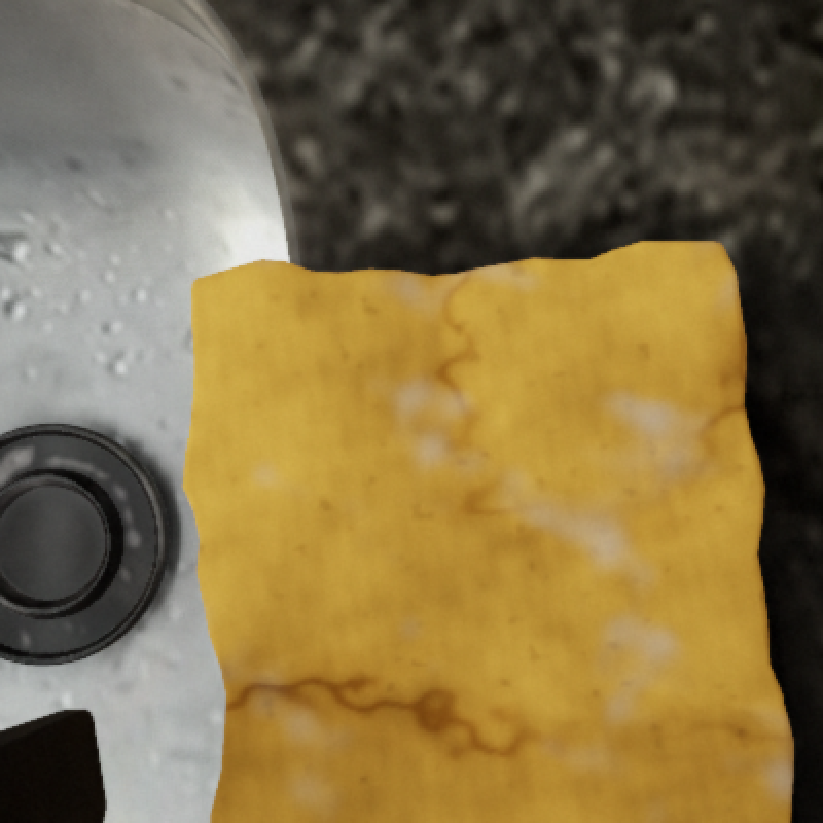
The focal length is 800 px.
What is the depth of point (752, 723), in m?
0.10
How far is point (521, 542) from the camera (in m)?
0.10
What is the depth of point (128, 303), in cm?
24.7
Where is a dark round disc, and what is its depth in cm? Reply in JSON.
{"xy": [3, 550], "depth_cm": 24.1}
